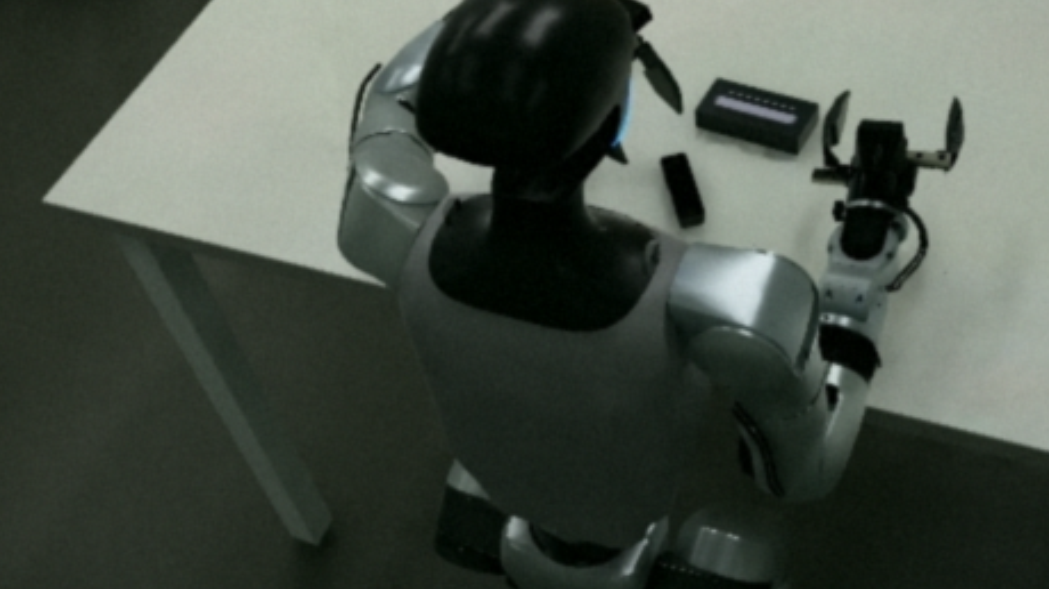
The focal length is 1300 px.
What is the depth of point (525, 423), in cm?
93.0
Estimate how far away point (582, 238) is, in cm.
83.8
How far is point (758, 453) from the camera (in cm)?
93.9
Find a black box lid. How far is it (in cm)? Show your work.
Pixel: (785, 133)
Opposite edges: (701, 100), (811, 130)
Apparent size = √((811 - 701)² + (130 - 100)²) = 114 px
Real size ≈ 11.5 cm
Depth = focal length × real size / apparent size = 1300 × 11.5 / 114 = 131.1 cm
